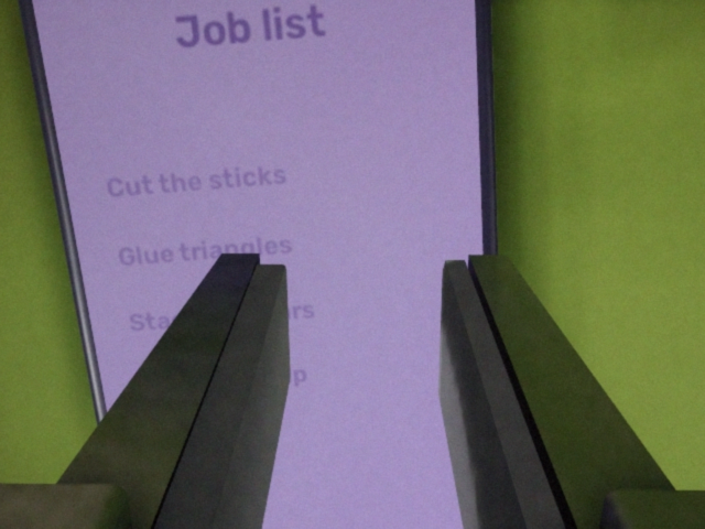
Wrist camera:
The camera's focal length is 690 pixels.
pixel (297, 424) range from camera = 12.3 cm.
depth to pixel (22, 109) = 11.9 cm.
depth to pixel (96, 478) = 4.0 cm.
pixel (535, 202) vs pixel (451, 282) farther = Pixel (535, 202).
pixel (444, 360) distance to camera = 7.2 cm.
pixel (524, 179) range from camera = 12.3 cm.
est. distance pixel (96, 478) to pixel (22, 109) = 9.7 cm.
